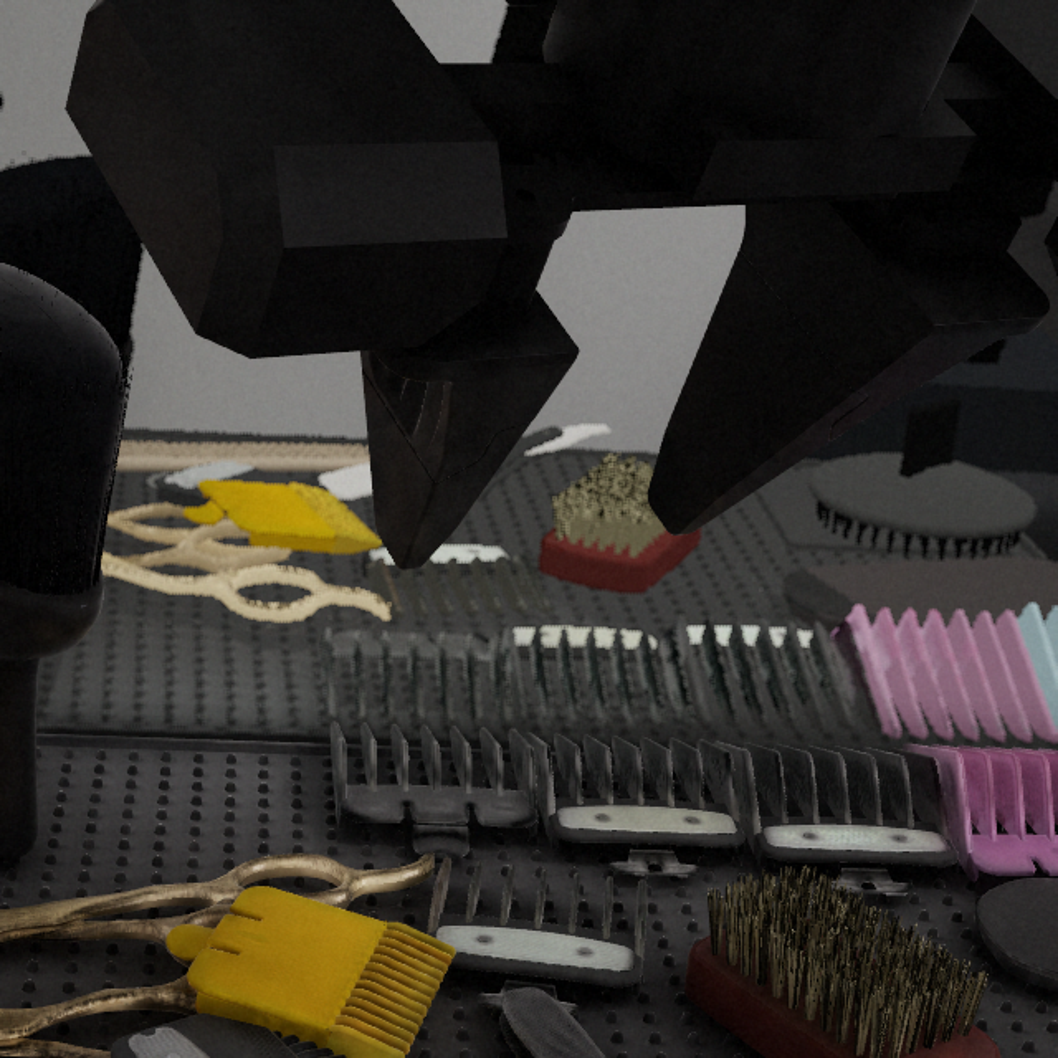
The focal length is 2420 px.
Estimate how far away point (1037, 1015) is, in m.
0.532
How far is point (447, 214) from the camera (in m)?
0.317
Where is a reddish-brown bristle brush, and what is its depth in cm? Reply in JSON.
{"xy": [772, 961], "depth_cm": 50.2}
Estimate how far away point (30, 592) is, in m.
0.498
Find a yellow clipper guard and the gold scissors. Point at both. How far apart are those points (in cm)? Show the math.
Yellow clipper guard: pixel (305, 939), depth ~ 50.0 cm
Gold scissors: pixel (205, 895), depth ~ 53.5 cm
Gap in the image plane ~ 2.5 cm
Depth gap = 53.5 - 50.0 = 3.5 cm
Total distance = sqrt(gap in the image plane**2 + depth gap**2) = sqrt(2.5**2 + 3.5**2) = 4.3 cm
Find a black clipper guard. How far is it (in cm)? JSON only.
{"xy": [896, 784], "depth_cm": 60.6}
